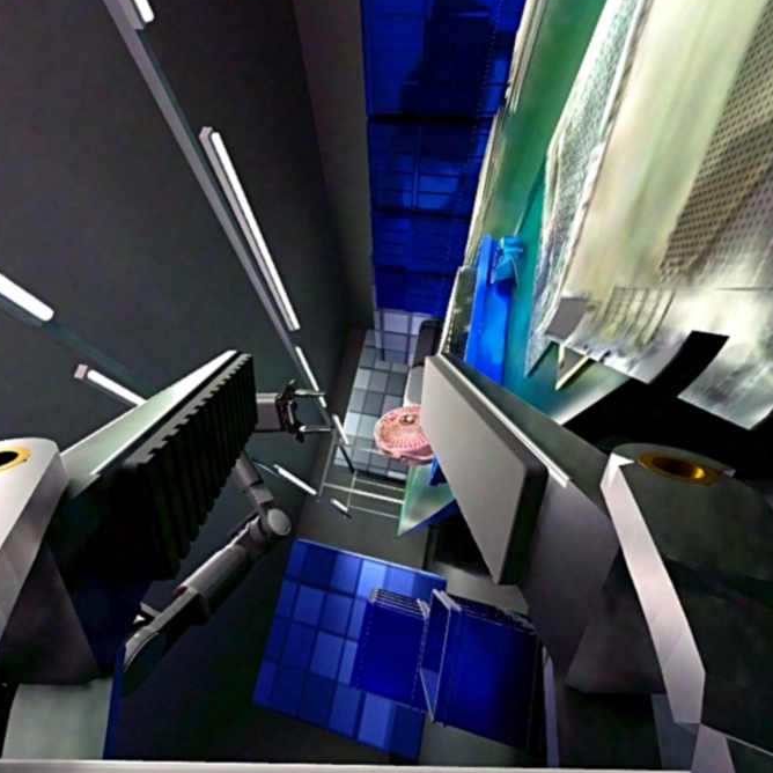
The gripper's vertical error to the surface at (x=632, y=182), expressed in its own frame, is 7.0 cm up.
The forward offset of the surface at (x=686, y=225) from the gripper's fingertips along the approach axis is 5.3 cm.
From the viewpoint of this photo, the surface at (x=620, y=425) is 21.5 cm away.
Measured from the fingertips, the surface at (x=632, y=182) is 20.3 cm away.
